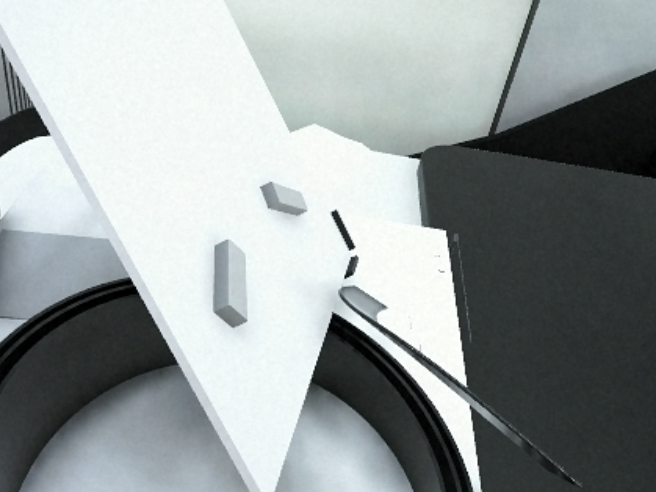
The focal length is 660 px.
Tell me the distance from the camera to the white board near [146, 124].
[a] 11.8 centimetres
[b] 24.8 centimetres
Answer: [b]
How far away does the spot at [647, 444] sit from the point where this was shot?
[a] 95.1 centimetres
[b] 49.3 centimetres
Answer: [b]
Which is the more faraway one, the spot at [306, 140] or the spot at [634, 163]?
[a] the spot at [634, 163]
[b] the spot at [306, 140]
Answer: [a]
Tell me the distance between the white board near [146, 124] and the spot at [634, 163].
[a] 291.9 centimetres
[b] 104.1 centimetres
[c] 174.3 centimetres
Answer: [c]
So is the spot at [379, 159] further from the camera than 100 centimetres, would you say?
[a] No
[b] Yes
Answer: [a]
